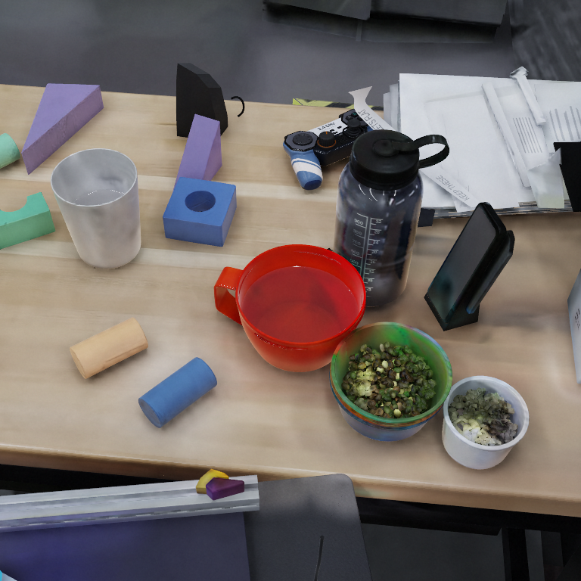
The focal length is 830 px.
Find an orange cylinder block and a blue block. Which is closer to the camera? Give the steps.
Orange cylinder block: at (97, 346), depth ~ 88.5 cm
Blue block: at (189, 192), depth ~ 104.1 cm
Depths: 88.5 < 104.1
Closer to the camera: orange cylinder block
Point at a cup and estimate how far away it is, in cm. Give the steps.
Position in the image: (110, 196)
Edge pixels: (92, 149), (99, 268)
Apparent size = sqrt((99 - 92)**2 + (268 - 149)**2) = 119 px
Actual size ~ 14.1 cm
Depth = focal length * actual size / apparent size = 830 * 14.1 / 119 = 98.3 cm
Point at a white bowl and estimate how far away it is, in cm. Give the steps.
Position in the image: (480, 457)
Edge pixels: (461, 464), (502, 381)
Apparent size = sqrt((502 - 461)**2 + (464 - 381)**2) = 93 px
Actual size ~ 9.4 cm
Depth = focal length * actual size / apparent size = 830 * 9.4 / 93 = 83.9 cm
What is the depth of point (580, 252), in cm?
103.7
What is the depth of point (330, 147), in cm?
109.4
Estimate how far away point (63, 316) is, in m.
0.957
